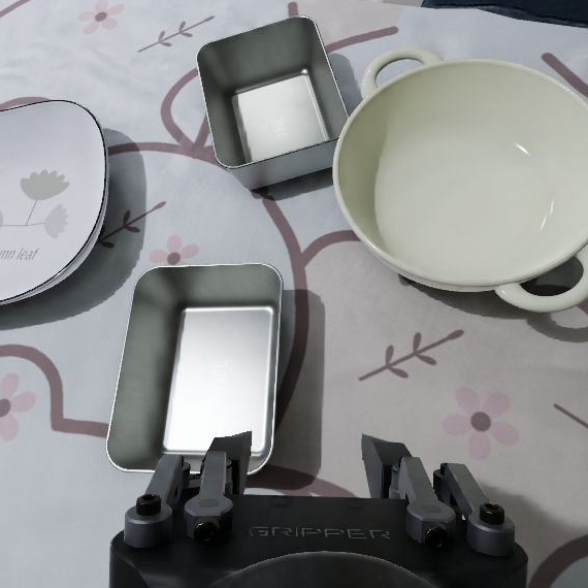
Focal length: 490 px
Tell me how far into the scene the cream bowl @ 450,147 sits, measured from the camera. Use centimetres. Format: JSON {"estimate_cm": 37.6}
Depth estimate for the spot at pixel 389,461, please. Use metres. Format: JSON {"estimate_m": 0.168}
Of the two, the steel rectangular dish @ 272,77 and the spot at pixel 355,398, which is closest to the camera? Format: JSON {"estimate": "spot at pixel 355,398"}
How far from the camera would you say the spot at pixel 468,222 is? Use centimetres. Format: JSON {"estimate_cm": 34.9}
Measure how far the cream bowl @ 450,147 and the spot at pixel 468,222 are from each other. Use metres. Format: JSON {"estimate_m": 0.067}
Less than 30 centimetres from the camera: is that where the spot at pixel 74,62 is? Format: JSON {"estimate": false}
